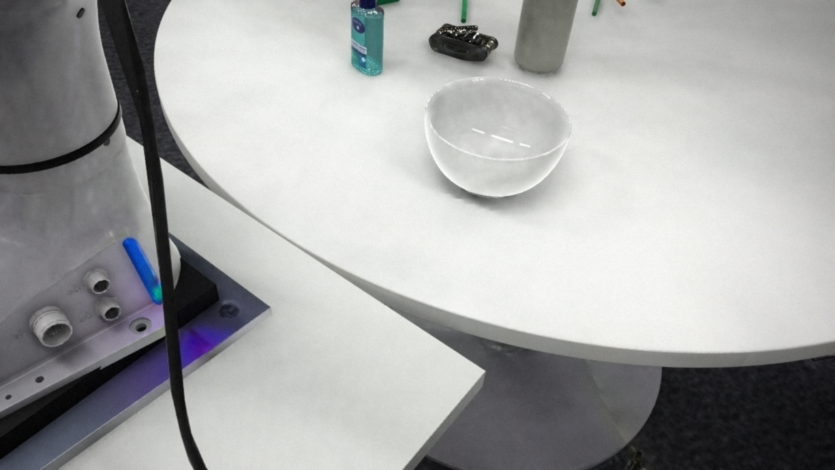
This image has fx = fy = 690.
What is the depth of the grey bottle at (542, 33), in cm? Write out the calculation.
True size ≈ 6.9 cm
Edges: (518, 29), (569, 39)
Size in pixels = √((569 - 518)² + (39 - 29)²) = 52 px
Depth = focal length · true size / size in pixels = 690 · 6.9 / 52 = 91.6 cm
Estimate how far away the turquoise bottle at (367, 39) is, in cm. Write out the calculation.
True size ≈ 8.6 cm
Edges: (367, 9), (367, 75)
Size in pixels = 75 - 9 = 66 px
Depth = focal length · true size / size in pixels = 690 · 8.6 / 66 = 89.9 cm
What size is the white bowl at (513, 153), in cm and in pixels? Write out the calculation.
True size ≈ 14.5 cm
Edges: (426, 137), (569, 137)
Size in pixels = 569 - 426 = 143 px
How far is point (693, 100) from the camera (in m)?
0.912
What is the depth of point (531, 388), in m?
1.426
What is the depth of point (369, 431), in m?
0.533
